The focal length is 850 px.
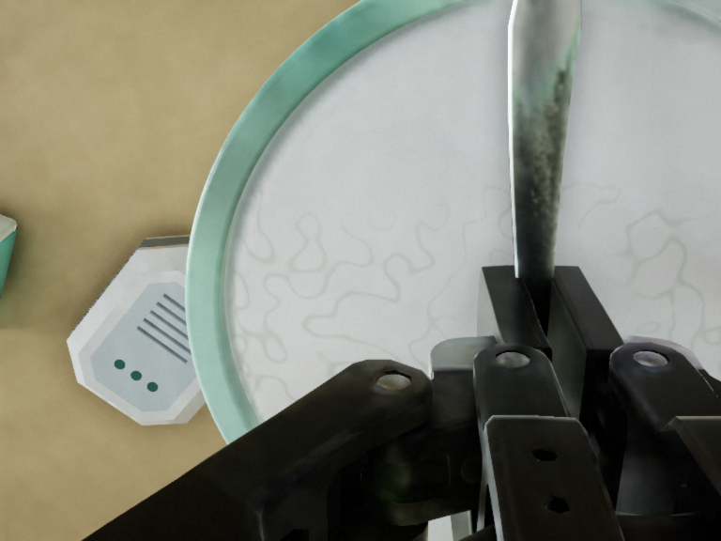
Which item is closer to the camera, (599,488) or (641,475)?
(599,488)

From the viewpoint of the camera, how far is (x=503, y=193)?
0.18 meters

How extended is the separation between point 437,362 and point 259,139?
0.07 metres

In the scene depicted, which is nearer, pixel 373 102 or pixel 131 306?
pixel 373 102

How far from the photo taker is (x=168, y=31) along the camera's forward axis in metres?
0.24

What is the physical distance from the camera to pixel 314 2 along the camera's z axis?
0.770 ft

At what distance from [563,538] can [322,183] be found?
0.11 meters

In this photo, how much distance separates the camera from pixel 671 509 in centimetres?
10.3

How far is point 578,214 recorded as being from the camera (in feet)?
0.59

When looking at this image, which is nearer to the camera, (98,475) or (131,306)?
(131,306)

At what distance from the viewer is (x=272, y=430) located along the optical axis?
0.355 feet

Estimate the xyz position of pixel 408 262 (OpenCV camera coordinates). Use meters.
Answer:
(0.011, -0.002, 0.187)

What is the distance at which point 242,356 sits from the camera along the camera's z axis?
0.20 m

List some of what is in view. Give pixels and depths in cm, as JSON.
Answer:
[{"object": "round food container", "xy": [217, 374], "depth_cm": 20.0}, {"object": "metal utensil", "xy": [529, 51], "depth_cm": 15.1}]

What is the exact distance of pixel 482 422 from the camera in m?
0.11

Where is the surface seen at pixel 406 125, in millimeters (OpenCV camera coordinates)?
(9, -30, 175)

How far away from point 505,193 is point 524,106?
0.03 metres

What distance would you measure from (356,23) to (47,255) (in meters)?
0.15
